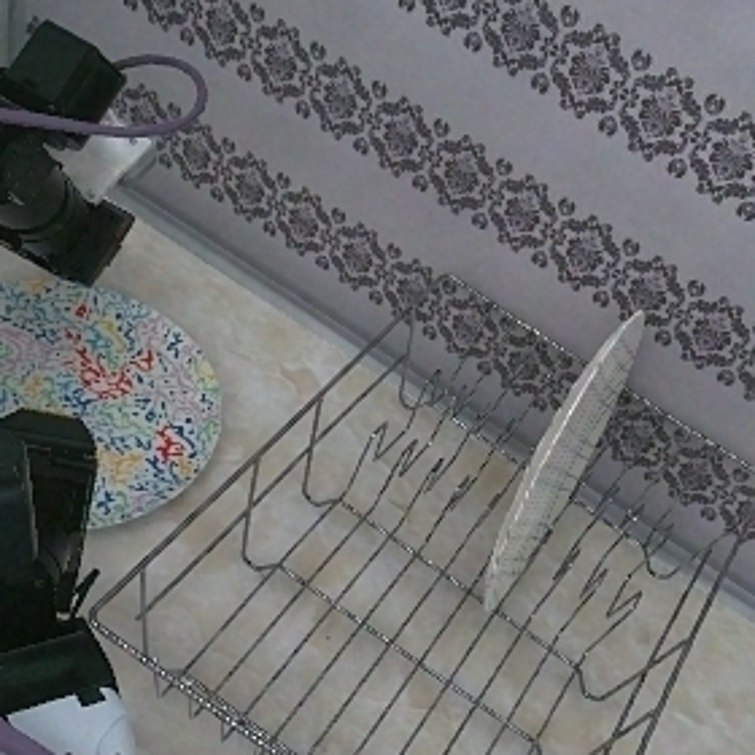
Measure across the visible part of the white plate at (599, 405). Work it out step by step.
Actual size: about 24.3 cm
Edges: (484, 609), (631, 316)
Size in the image = sqrt((631 - 484)^2 + (609 - 316)^2) = 328 px
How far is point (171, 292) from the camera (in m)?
0.974
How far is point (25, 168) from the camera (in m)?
0.653
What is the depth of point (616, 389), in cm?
91.2
